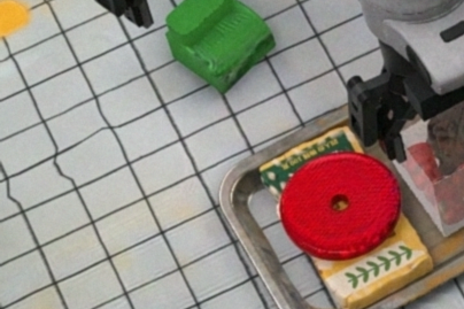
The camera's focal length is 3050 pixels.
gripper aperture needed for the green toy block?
0.08 m
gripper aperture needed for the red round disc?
0.10 m
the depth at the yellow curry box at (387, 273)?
2.39 m
